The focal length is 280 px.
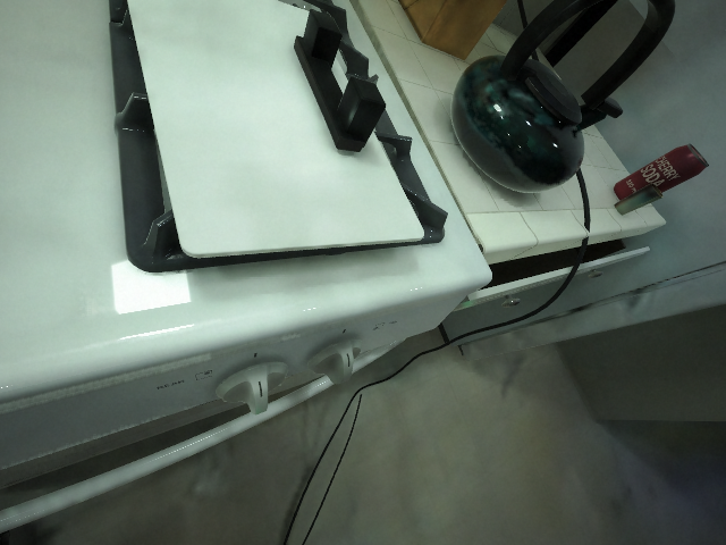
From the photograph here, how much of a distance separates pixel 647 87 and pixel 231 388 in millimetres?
1097

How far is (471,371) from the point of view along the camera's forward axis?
141.8 centimetres

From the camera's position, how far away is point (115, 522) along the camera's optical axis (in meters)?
0.713

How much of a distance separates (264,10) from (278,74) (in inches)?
3.82

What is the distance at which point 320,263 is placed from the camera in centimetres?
22.1

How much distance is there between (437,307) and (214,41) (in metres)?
0.311

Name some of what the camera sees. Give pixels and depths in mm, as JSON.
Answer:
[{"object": "red can", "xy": [657, 173], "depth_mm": 550}, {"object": "dark green kettle", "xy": [497, 147], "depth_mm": 332}, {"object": "white board", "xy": [245, 149], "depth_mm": 193}, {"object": "stove knob", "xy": [337, 365], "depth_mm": 252}, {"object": "oven door", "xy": [13, 517], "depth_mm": 198}]

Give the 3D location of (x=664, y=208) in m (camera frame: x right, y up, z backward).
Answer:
(0.759, 0.162, -0.709)

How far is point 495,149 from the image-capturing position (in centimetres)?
33.5

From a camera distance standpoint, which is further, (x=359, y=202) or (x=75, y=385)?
(x=359, y=202)

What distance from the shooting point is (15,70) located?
18.5 cm

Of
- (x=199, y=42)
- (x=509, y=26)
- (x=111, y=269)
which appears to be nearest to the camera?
(x=111, y=269)

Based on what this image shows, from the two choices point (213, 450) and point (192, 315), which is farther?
point (213, 450)

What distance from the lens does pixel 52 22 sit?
0.696 ft

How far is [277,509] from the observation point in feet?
2.836

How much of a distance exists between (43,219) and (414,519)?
4.335 feet

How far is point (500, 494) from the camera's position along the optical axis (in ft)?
3.986

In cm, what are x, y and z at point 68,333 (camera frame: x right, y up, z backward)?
(-14.6, -3.0, -13.9)
